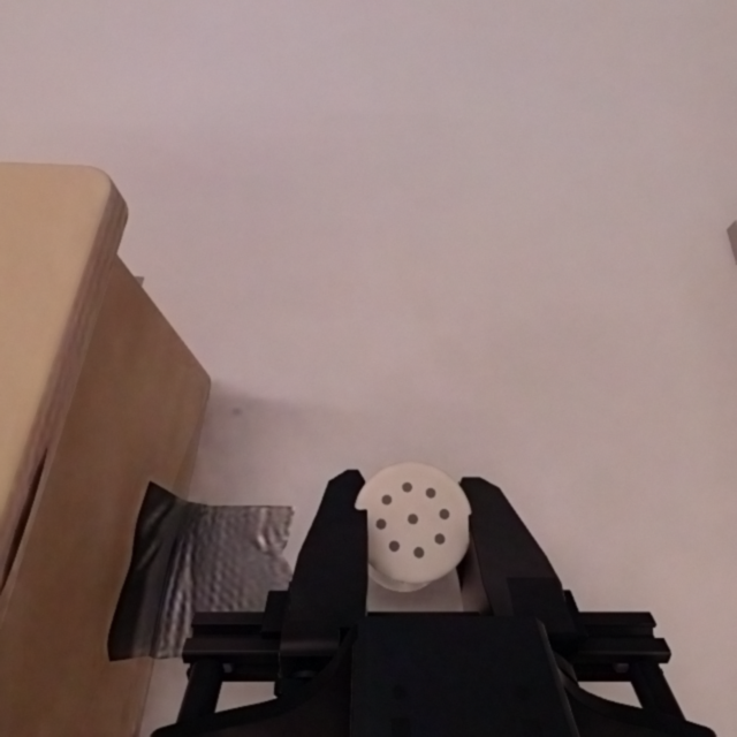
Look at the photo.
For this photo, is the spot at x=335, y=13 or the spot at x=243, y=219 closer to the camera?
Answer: spot at x=243, y=219
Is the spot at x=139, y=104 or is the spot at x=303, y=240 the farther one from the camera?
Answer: spot at x=139, y=104
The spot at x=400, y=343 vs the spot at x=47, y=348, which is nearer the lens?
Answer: spot at x=47, y=348
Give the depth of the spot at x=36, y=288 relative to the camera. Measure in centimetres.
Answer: 10.6
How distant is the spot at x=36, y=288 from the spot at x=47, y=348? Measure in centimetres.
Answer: 1.4
